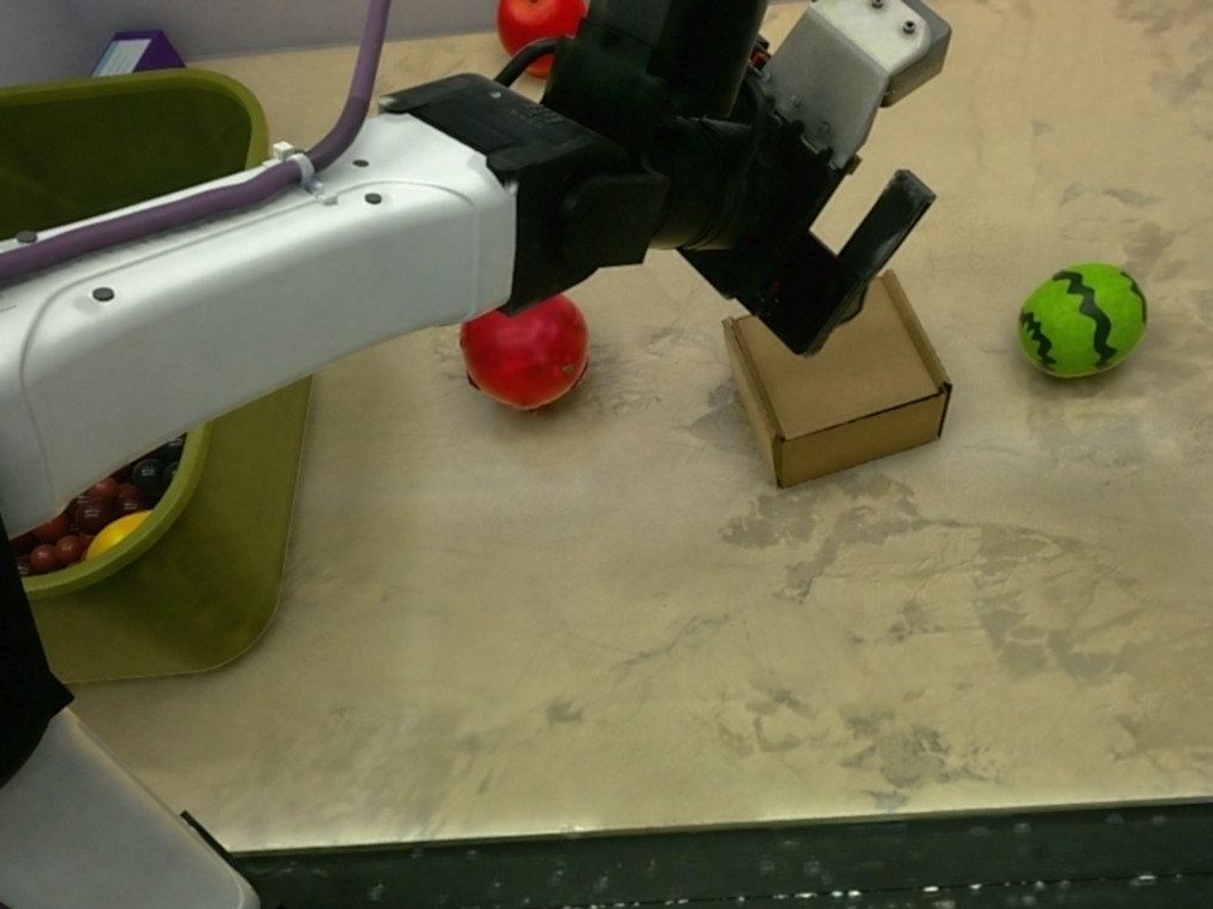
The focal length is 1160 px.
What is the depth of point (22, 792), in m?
0.340
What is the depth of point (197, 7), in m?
0.999
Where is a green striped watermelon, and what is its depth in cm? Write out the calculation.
Pixel: (1110, 316)
Edge pixels: (1030, 360), (1135, 281)
Size in the image = sqrt((1135 - 1030)**2 + (360 - 281)**2) = 131 px
Real size ~ 8.1 cm
Depth = focal length * real size / size in the image = 1160 * 8.1 / 131 = 71.7 cm
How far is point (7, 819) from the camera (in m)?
0.344
